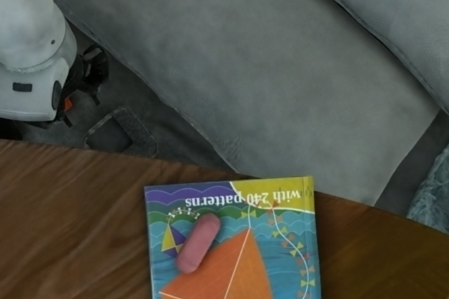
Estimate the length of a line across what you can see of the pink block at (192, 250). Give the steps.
Real size ≈ 5.9 cm
Edge pixels: (181, 271), (214, 214)
Size in the image = sqrt((214 - 181)^2 + (271 - 214)^2) = 66 px
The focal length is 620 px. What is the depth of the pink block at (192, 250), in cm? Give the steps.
Distance from the camera = focal length * real size / size in the image = 620 * 5.9 / 66 = 55.4 cm
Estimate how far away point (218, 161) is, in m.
1.109
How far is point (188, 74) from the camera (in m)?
0.918
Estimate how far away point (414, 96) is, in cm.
103.2
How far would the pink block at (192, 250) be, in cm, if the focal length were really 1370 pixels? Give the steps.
Distance from the camera = focal length * real size / size in the image = 1370 * 5.9 / 66 = 122.5 cm
